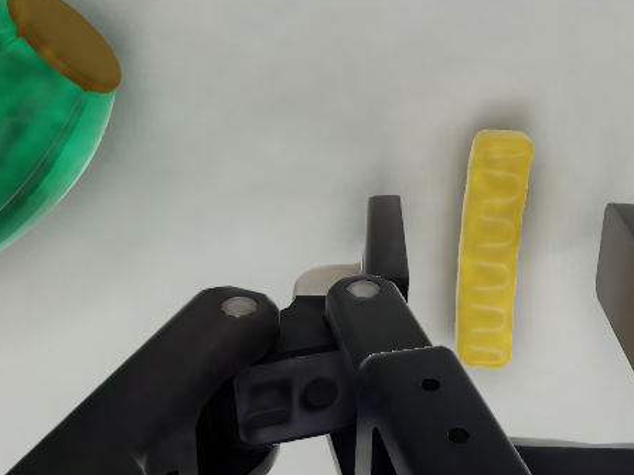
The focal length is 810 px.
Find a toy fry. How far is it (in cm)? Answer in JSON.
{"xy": [501, 151], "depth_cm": 16.4}
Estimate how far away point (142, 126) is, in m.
0.176
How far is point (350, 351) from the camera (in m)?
0.109
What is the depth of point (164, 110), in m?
0.175
